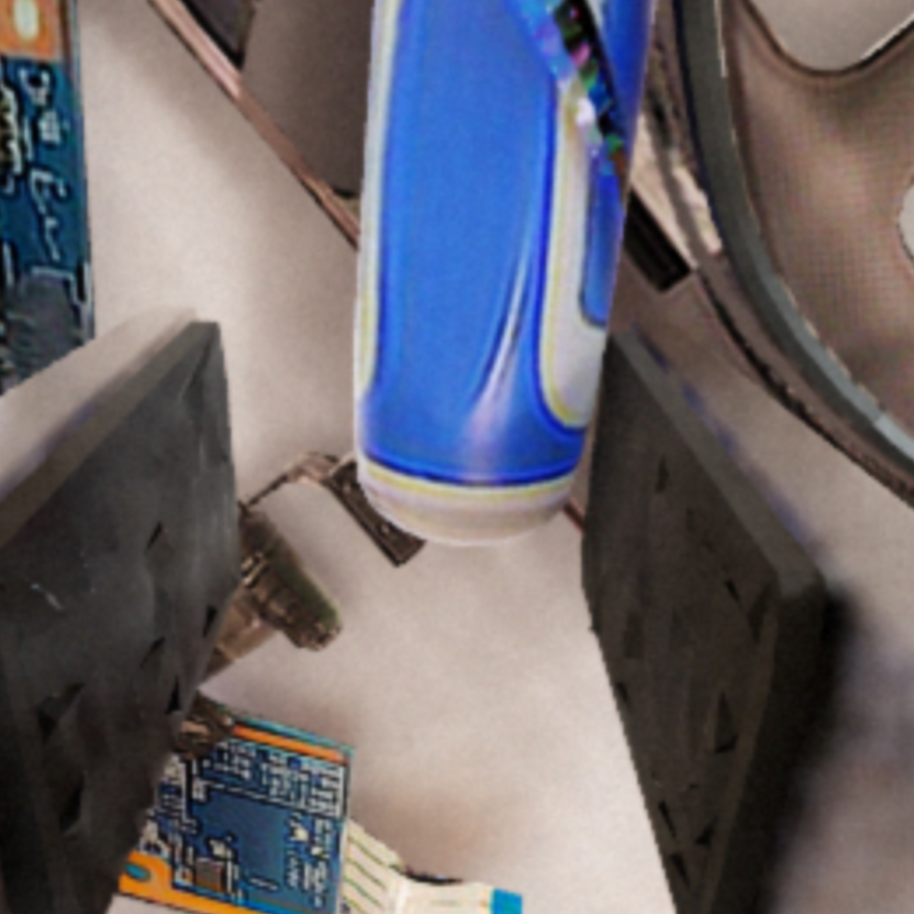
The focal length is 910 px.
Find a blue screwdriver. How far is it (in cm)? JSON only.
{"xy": [558, 33], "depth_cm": 5.9}
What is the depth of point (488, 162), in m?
0.062
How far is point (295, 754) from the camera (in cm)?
12.3
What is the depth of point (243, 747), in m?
0.124
